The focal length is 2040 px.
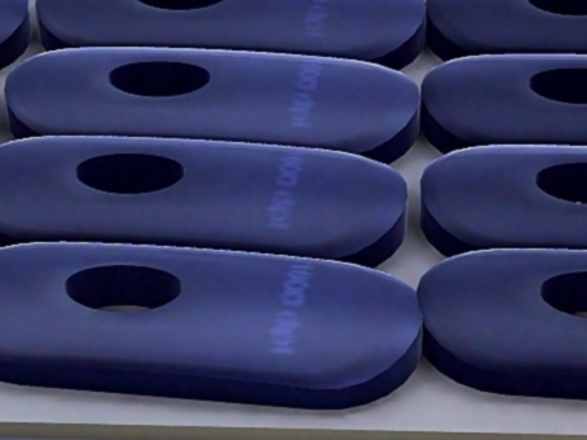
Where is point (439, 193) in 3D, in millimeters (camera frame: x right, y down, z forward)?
(18, -3, 256)

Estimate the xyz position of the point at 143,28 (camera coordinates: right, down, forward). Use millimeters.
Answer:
(-21, -27, 290)

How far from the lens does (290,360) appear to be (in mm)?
231

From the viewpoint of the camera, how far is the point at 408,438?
0.230 metres

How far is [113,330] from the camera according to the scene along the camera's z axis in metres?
0.235

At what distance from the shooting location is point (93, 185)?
0.265 meters

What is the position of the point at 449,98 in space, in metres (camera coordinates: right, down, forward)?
(0.021, -0.016, 0.273)

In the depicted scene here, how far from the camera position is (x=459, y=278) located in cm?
24.1

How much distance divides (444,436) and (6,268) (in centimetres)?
5.7

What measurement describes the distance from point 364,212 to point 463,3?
0.052 m

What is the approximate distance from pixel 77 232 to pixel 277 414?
0.038 meters

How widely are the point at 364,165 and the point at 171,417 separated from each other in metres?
0.048

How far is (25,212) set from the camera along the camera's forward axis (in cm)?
25.5

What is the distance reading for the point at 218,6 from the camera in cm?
29.2

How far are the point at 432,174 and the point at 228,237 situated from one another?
0.092 feet

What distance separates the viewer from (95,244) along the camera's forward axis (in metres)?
0.250

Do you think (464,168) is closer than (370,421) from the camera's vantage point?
No

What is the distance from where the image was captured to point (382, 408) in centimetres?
23.2

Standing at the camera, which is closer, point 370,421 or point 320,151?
point 370,421

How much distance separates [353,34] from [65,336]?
75 millimetres
